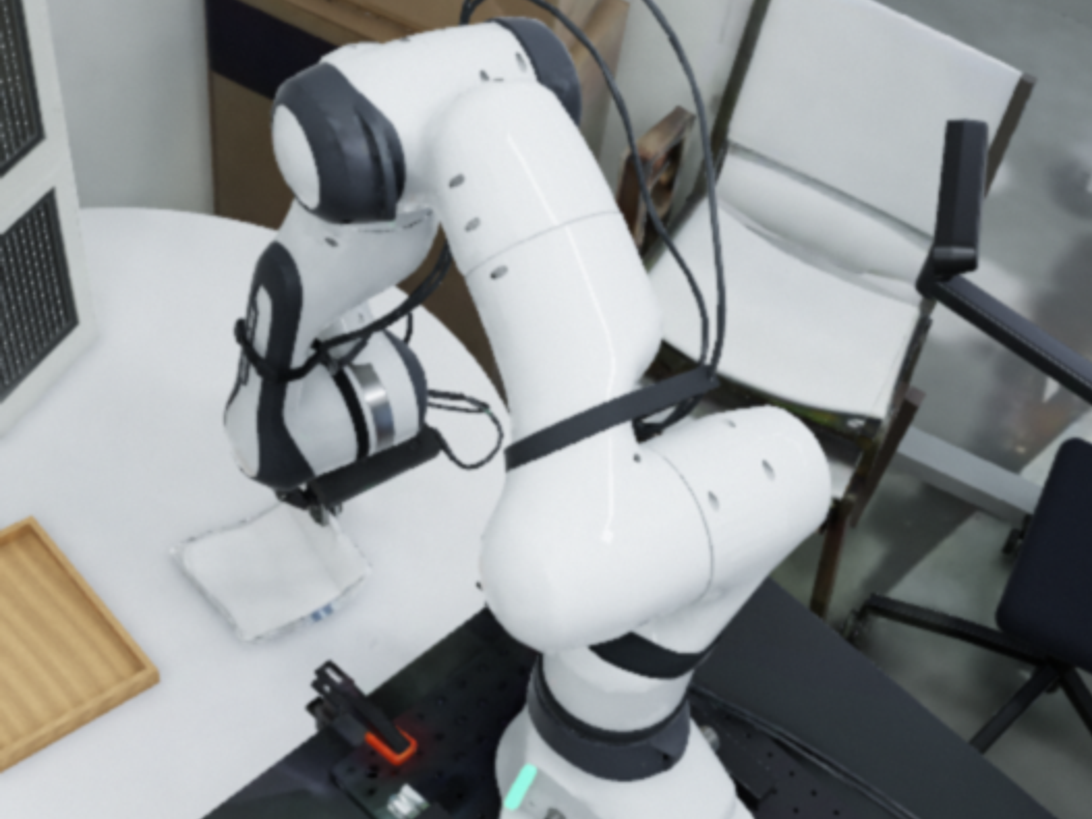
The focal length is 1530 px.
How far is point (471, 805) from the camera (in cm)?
127.4
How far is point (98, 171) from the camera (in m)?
2.255
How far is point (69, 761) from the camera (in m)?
1.514
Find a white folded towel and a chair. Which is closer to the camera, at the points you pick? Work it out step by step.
White folded towel: at (253, 589), depth ≈ 163.9 cm
Chair: at (848, 92), depth ≈ 224.1 cm
Depths: 163.9 < 224.1
Closer: white folded towel
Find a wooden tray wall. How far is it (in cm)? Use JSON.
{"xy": [148, 662], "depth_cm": 156.4}
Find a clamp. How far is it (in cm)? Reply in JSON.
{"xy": [332, 695], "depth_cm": 128.7}
